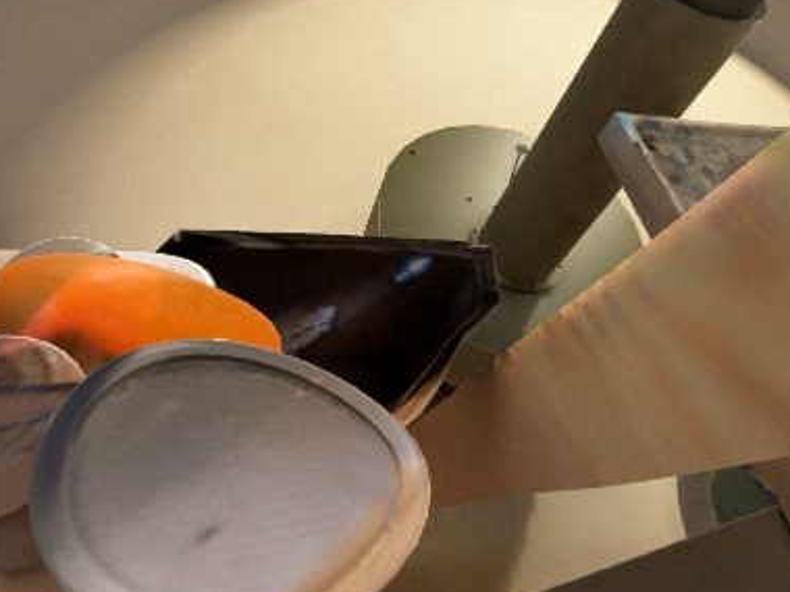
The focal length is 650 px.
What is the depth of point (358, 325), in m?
0.86
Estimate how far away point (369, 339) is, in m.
0.89
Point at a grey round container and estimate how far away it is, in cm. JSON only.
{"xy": [262, 549], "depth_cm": 21.0}
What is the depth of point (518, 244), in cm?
116.0
